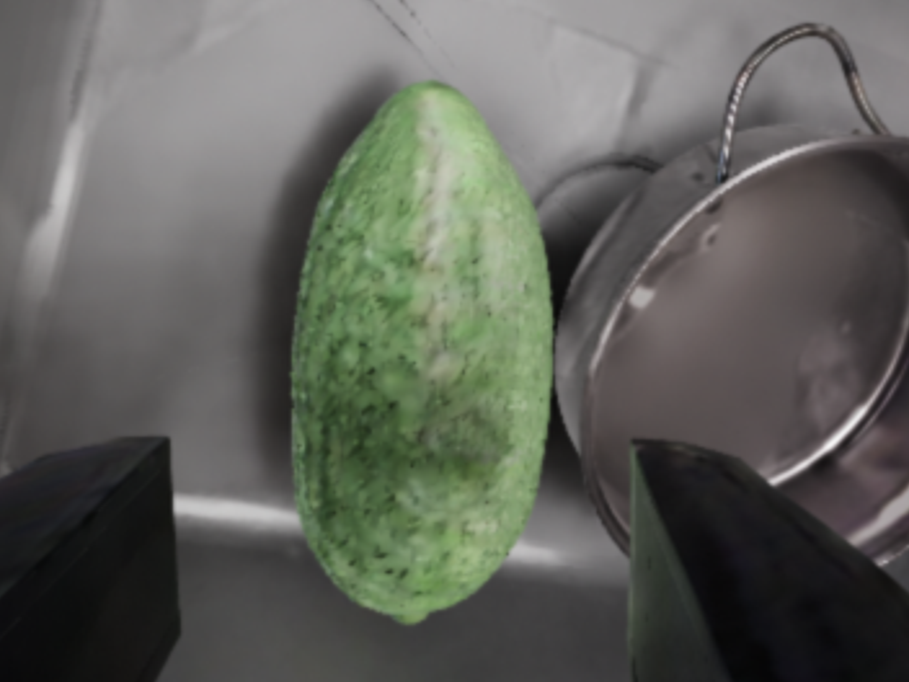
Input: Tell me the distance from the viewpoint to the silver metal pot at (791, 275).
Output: 182 millimeters.
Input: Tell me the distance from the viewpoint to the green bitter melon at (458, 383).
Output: 124 millimeters.
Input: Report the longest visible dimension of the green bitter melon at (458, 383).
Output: 86 millimeters.
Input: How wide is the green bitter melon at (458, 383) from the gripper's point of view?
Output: 40 millimeters.
